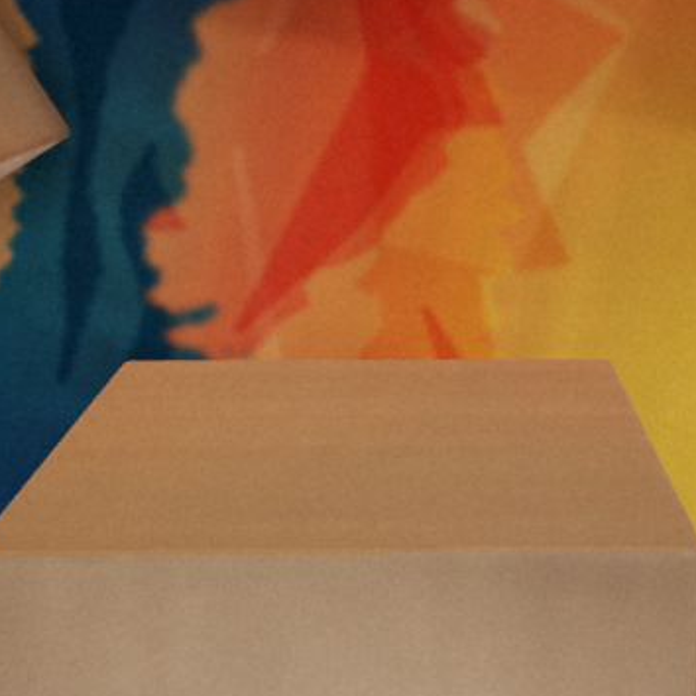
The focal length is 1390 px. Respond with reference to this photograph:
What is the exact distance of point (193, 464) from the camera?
5.28 inches

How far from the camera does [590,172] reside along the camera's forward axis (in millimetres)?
217

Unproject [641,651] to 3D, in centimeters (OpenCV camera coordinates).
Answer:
(2.4, 2.5, 11.4)

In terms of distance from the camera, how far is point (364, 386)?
0.159m

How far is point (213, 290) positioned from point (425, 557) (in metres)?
0.120

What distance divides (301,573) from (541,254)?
11.7cm

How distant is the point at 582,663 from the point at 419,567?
0.016m

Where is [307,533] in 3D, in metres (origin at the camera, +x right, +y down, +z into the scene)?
(-0.003, 0.015, 0.117)

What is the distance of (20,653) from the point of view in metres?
0.117

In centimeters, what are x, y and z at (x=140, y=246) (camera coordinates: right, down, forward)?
(-3.3, -1.6, 22.5)

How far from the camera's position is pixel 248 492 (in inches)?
4.99

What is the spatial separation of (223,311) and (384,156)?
0.036 metres

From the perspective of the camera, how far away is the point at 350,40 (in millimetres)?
214

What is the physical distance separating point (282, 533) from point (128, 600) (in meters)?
0.013

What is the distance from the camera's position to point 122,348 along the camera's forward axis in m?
0.230

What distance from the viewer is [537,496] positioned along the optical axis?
12.4 centimetres

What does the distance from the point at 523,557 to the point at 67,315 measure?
133mm

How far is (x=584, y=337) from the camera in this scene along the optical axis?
0.224m
